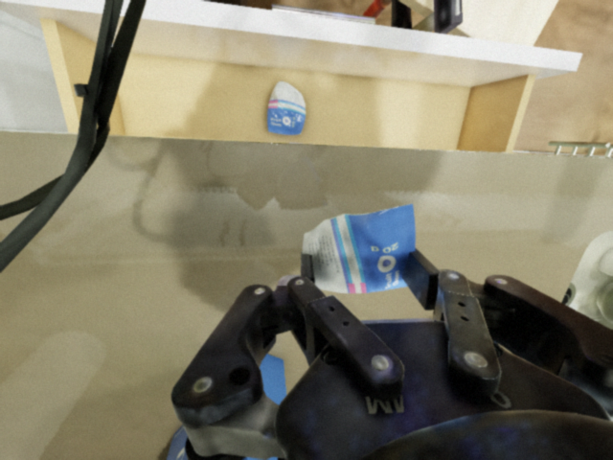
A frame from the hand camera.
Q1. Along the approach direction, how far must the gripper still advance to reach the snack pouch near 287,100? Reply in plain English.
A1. The approach-axis offset between the TCP and the snack pouch near 287,100 is 255 millimeters.

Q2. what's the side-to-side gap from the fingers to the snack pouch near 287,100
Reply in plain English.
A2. The left-right offset of the snack pouch near 287,100 with respect to the end effector is 57 millimeters to the left.

